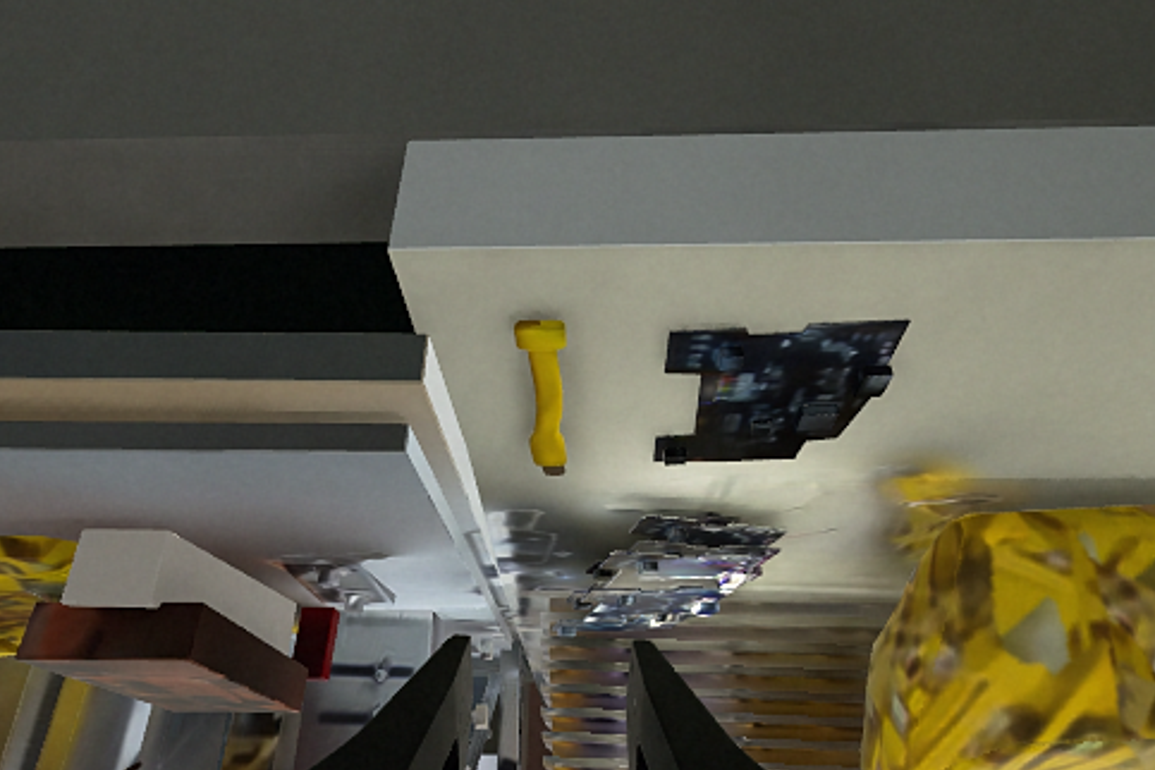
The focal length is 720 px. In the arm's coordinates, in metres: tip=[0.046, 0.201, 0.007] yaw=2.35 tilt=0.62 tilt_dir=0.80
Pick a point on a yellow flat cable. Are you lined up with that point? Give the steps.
Yellow flat cable: pixel (546, 426)
Spot straight below the gripper: (558, 309)
Error right in the image ~ -0.003 m
Error up in the image ~ -0.040 m
Image right, in the arm's axes = (cos(yaw), sin(yaw)) = (cos(2.35), sin(2.35)) = (-0.703, 0.711)
Image up, in the arm's axes = (-sin(yaw), cos(yaw)) = (-0.711, -0.703)
Move = error right * image right + error up * image up = -0.003 * (-0.703, 0.711) + (-0.040) * (-0.711, -0.703) = (0.031, 0.026) m
New position = tip + move = (0.046, 0.201) + (0.031, 0.026) = (0.077, 0.227) m
Length of the move = sqrt(0.031**2 + 0.026**2) = 0.040 m
Lined up (within 0.02 m)? 0.040 >= 0.02, so no
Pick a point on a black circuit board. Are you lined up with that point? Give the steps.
Black circuit board: pixel (804, 393)
Spot straight below the gripper: (558, 309)
Error right in the image ~ 0.060 m
Error up in the image ~ -0.028 m
Image right, in the arm's axes = (cos(yaw), sin(yaw)) = (cos(2.35), sin(2.35)) = (-0.703, 0.711)
Image up, in the arm's axes = (-sin(yaw), cos(yaw)) = (-0.711, -0.703)
Move = error right * image right + error up * image up = 0.060 * (-0.703, 0.711) + (-0.028) * (-0.711, -0.703) = (-0.022, 0.062) m
New position = tip + move = (0.046, 0.201) + (-0.022, 0.062) = (0.024, 0.263) m
Length of the move = sqrt((-0.022)**2 + 0.062**2) = 0.066 m
Lined up (within 0.02 m)? 0.066 >= 0.02, so no
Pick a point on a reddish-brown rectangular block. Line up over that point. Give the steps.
Reddish-brown rectangular block: pixel (96, 651)
Spot straight below the gripper: (558, 309)
Error right in the image ~ -0.123 m
Error up in the image ~ -0.084 m
Image right, in the arm's axes = (cos(yaw), sin(yaw)) = (cos(2.35), sin(2.35)) = (-0.703, 0.711)
Image up, in the arm's axes = (-sin(yaw), cos(yaw)) = (-0.711, -0.703)
Move = error right * image right + error up * image up = -0.123 * (-0.703, 0.711) + (-0.084) * (-0.711, -0.703) = (0.146, -0.028) m
New position = tip + move = (0.046, 0.201) + (0.146, -0.028) = (0.192, 0.173) m
Length of the move = sqrt(0.146**2 + (-0.028)**2) = 0.149 m
Lined up before moving (within 0.02 m)? 0.149 >= 0.02, so no
